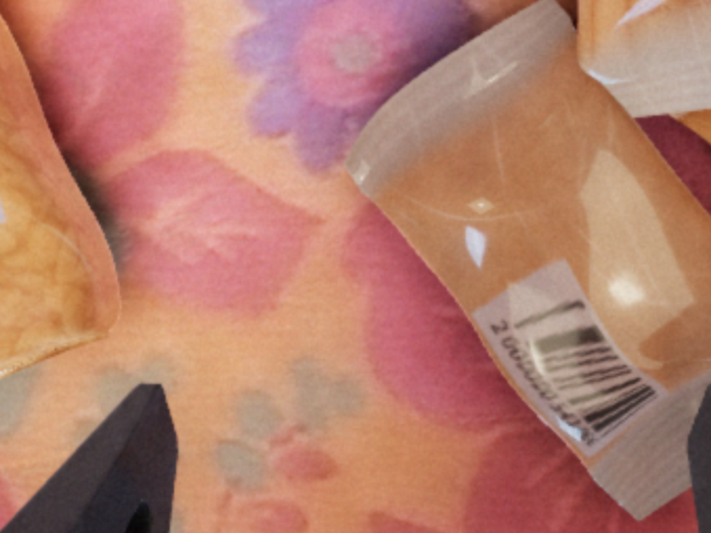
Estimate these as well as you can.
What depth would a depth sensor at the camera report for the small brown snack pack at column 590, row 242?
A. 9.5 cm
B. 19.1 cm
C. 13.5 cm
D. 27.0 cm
C. 13.5 cm
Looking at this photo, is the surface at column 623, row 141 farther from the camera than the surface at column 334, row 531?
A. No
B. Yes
A. No
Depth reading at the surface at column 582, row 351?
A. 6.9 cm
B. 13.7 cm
B. 13.7 cm
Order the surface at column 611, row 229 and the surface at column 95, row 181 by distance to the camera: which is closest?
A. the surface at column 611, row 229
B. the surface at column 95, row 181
A. the surface at column 611, row 229
